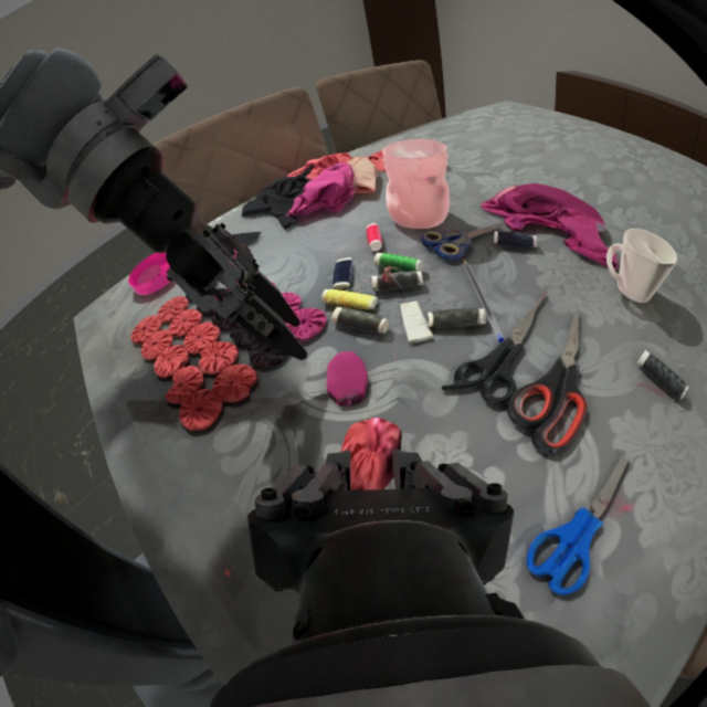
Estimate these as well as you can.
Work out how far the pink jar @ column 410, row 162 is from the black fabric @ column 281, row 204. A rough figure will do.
28 centimetres

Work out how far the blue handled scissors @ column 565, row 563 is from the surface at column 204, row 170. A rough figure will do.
83 centimetres

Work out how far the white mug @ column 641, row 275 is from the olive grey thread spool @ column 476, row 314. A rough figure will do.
21 centimetres

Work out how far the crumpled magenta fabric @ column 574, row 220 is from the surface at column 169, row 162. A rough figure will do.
73 centimetres

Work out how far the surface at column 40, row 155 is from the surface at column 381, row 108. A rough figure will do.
90 centimetres

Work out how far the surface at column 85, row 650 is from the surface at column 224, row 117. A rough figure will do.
90 centimetres

